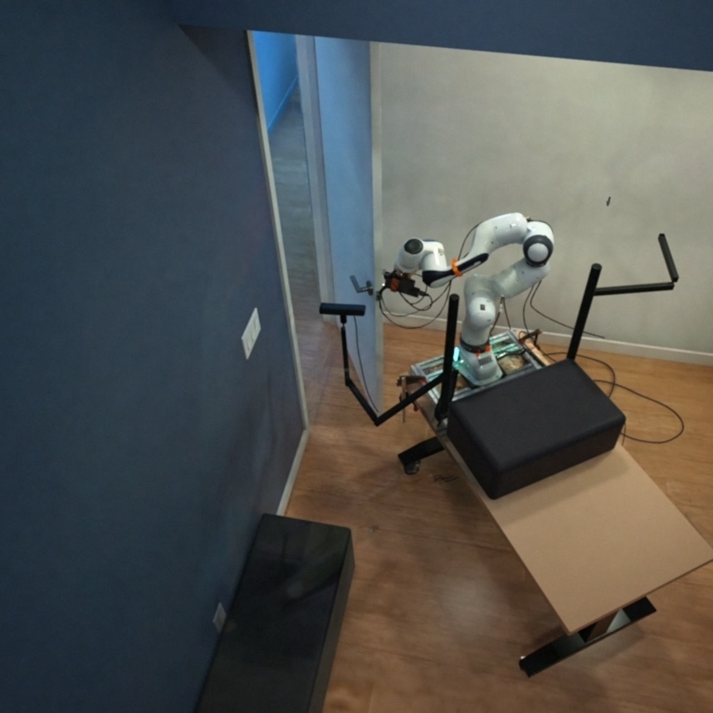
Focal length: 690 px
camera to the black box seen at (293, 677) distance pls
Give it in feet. 8.2
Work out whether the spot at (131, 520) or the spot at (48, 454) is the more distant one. spot at (131, 520)
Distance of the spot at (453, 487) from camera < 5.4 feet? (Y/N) N
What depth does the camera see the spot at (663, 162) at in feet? 10.1
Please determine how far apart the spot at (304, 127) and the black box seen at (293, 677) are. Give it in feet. 7.8
